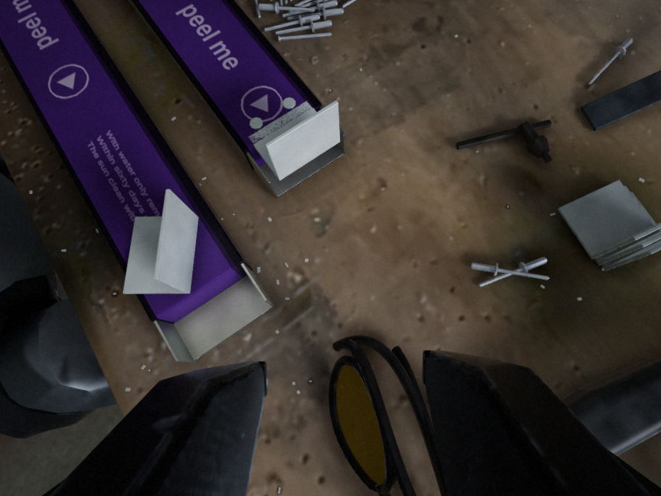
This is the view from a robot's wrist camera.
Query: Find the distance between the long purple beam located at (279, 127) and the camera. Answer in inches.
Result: Close to 8.7 inches.
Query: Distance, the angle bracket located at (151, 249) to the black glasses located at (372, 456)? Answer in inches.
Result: Close to 5.9 inches.
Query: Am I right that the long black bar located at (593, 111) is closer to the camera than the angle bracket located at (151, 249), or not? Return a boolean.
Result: False
